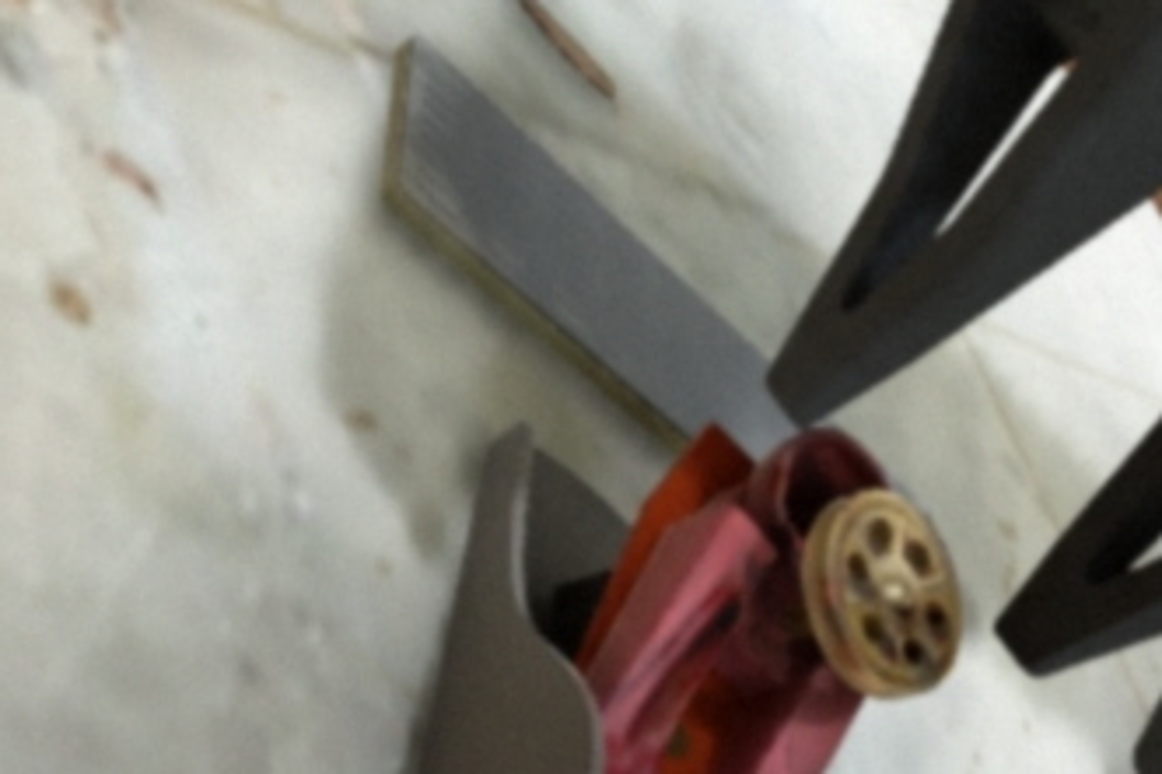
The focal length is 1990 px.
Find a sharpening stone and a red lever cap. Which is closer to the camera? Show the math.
Sharpening stone: at (428, 176), depth ≈ 34.5 cm
Red lever cap: at (796, 541), depth ≈ 29.8 cm
Depths: 29.8 < 34.5
Closer to the camera: red lever cap
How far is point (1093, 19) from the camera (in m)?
0.25
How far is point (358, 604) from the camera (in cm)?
28.1
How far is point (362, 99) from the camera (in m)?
0.35
